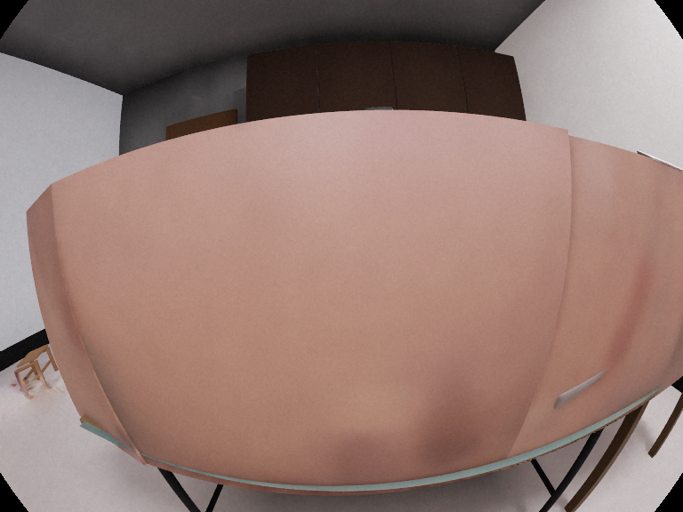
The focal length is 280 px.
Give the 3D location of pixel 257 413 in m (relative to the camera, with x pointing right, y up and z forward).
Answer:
(-0.089, -0.167, 0.254)

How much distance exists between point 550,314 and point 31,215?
0.75 m

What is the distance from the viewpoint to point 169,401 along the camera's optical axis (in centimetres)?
25.6

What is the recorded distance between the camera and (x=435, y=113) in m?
0.19

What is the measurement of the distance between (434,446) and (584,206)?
0.31m

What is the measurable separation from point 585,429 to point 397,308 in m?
0.43

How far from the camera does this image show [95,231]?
0.21 m

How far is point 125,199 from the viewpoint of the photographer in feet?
0.68

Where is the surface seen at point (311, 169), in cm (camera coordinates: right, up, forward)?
(-2.2, 6.5, 20.1)

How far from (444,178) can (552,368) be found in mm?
260

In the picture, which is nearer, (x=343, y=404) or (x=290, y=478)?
(x=343, y=404)

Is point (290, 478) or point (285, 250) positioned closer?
point (285, 250)

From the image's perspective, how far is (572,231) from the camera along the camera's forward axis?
0.689 ft

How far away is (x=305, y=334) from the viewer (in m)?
0.23

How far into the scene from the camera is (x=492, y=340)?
231mm

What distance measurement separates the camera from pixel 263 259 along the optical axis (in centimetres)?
21.7

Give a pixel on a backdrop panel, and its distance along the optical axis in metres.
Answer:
(349,356), 0.235 metres

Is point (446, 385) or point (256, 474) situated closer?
point (446, 385)
